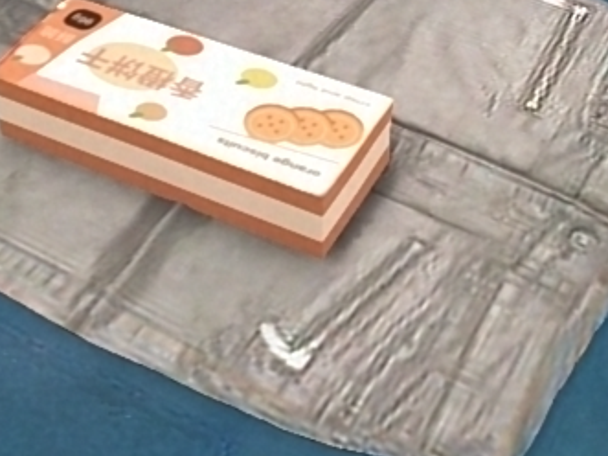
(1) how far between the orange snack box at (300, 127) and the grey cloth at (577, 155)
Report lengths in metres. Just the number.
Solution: 0.176
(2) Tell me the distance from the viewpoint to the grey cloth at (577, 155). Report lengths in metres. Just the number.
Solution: 0.801
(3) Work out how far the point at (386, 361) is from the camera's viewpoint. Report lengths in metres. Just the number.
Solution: 0.698
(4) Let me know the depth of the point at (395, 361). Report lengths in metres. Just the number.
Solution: 0.698
